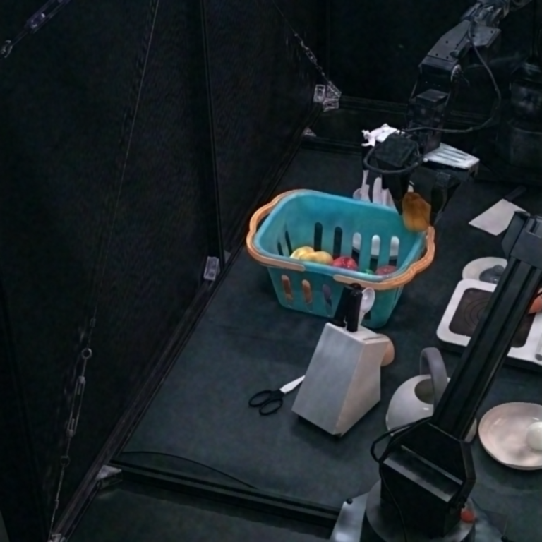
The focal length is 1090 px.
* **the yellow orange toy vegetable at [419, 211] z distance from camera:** 1.6 metres
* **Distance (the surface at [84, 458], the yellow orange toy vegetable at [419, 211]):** 0.6 metres
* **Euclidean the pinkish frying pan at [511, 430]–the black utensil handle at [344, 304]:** 0.3 metres
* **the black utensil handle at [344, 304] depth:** 1.5 metres
